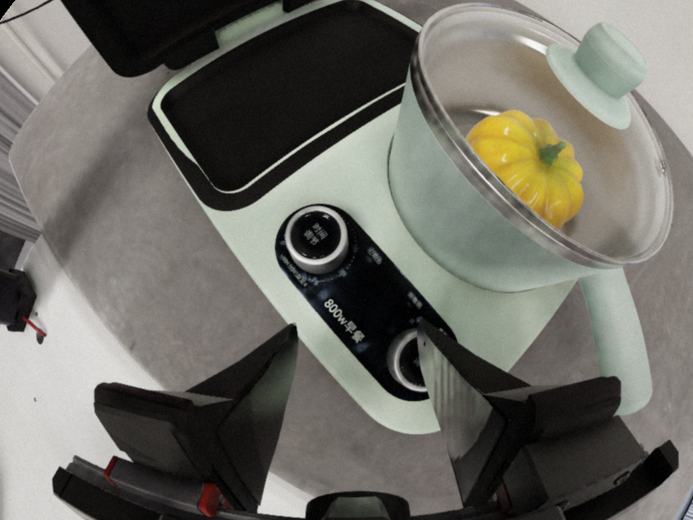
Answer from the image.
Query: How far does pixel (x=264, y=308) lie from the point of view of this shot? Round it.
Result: 0.22m
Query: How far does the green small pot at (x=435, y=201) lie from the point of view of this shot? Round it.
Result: 0.13m
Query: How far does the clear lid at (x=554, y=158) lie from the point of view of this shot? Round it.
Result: 0.08m
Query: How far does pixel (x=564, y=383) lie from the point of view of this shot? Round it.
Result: 0.20m
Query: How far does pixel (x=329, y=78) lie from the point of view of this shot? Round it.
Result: 0.22m
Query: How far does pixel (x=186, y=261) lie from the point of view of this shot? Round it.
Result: 0.23m
